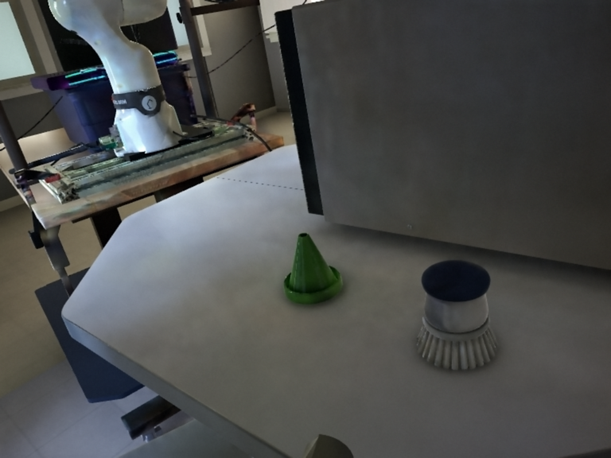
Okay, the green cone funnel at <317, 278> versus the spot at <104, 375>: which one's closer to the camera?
the green cone funnel at <317, 278>
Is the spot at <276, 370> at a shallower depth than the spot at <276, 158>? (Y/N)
Y
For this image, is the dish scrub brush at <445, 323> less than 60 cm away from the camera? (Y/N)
Y
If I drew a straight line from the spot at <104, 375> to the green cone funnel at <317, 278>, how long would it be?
112.8 cm
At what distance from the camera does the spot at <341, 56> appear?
54.5 cm
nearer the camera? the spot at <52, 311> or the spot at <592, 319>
the spot at <592, 319>
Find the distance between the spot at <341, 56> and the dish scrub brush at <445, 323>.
32.4 cm
